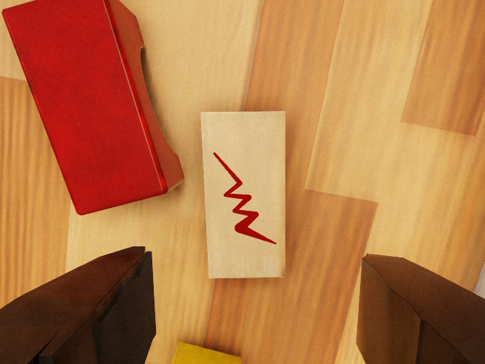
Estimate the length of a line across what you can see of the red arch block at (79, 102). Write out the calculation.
Real size ≈ 3.1 cm
Edge pixels: (40, 114), (144, 83)
Apparent size = √((144 - 40)² + (114 - 83)²) = 109 px
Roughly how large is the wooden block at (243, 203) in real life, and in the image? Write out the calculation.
Real size ≈ 5.9 cm
Edge pixels: (242, 111), (244, 278)
Apparent size = √((244 - 242)² + (278 - 111)²) = 167 px
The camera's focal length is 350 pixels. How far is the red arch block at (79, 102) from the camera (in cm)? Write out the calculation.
Depth = focal length · real size / apparent size = 350 · 3.1 / 109 = 10.0 cm
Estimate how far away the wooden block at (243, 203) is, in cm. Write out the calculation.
Depth = focal length · real size / apparent size = 350 · 5.9 / 167 = 12.4 cm
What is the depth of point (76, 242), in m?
0.144
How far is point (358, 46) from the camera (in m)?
0.128
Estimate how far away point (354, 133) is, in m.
0.135
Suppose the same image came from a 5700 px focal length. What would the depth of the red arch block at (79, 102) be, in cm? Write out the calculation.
Depth = focal length · real size / apparent size = 5700 · 3.1 / 109 = 162.1 cm
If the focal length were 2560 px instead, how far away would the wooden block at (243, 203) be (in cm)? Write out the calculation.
Depth = focal length · real size / apparent size = 2560 · 5.9 / 167 = 90.4 cm
